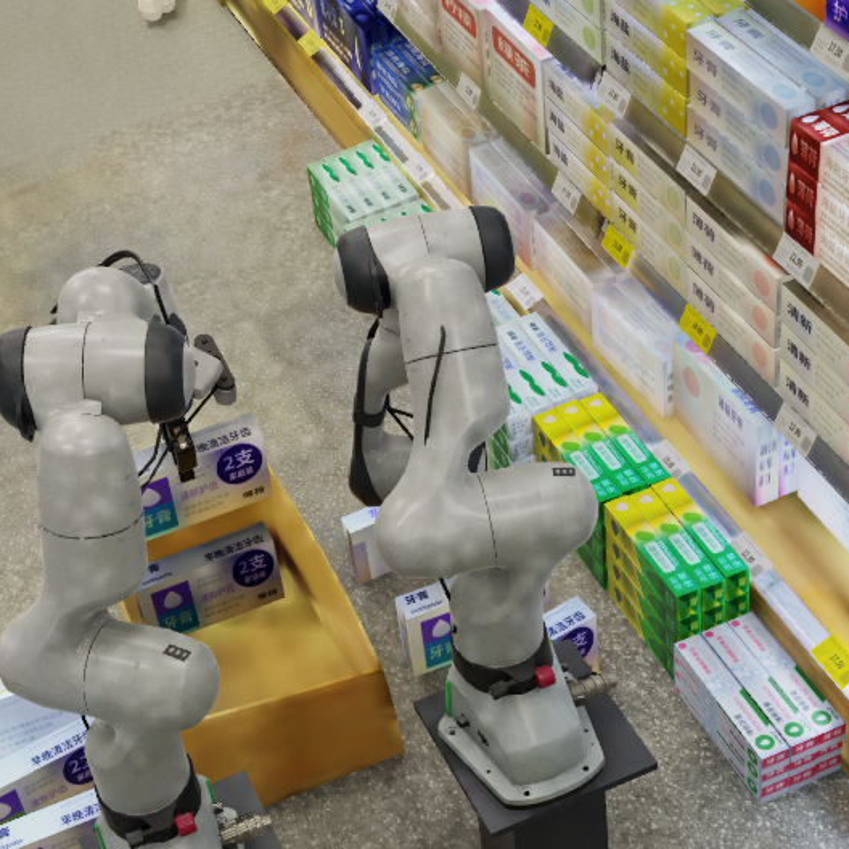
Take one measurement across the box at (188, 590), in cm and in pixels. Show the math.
Actual size ≈ 23.2 cm
Endpoints: (138, 609), (276, 558)
Size in the image = sqrt((276 - 138)^2 + (609 - 558)^2) = 147 px
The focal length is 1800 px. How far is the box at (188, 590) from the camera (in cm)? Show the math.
Depth = focal length * actual size / size in the image = 1800 * 23.2 / 147 = 284.1 cm
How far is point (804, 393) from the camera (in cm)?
240.3
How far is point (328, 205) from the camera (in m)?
3.527
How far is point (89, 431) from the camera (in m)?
1.827
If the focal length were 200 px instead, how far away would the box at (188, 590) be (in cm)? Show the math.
Depth = focal length * actual size / size in the image = 200 * 23.2 / 147 = 31.6 cm
